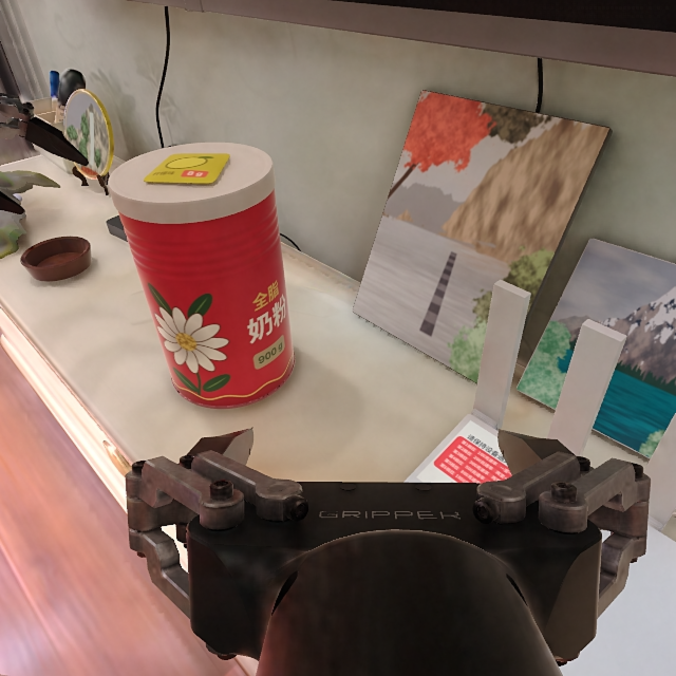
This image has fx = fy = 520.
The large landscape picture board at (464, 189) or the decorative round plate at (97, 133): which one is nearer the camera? large landscape picture board
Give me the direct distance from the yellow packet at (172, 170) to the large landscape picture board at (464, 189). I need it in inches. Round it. 11
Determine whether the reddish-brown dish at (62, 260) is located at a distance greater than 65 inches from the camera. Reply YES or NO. NO.
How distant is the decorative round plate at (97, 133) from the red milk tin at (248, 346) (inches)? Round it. 25
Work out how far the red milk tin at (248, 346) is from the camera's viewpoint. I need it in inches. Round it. 18
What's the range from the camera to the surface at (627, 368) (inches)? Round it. 18
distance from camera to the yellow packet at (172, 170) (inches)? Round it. 16
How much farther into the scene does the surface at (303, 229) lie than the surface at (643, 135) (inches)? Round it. 15
